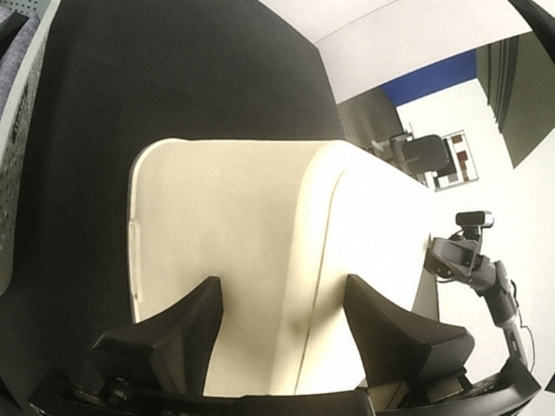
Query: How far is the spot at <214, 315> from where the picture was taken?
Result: 10.5cm.
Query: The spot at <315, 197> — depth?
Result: 9.5cm.
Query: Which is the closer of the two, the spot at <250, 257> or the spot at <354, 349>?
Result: The spot at <250, 257>.
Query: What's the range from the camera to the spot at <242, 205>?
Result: 11.2cm.
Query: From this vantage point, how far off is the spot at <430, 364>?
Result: 5.2cm.
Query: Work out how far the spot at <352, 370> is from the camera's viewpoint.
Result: 16.9cm.
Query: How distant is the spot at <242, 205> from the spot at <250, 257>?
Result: 2.3cm.
